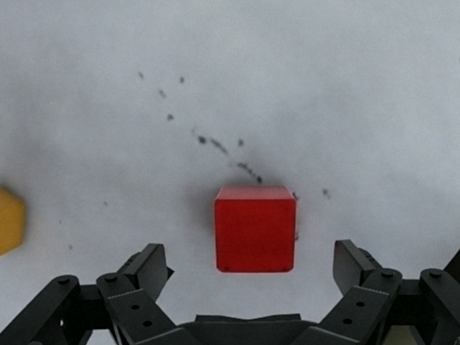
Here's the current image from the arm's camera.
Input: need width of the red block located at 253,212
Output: 47 mm
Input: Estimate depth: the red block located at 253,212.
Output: 165 mm
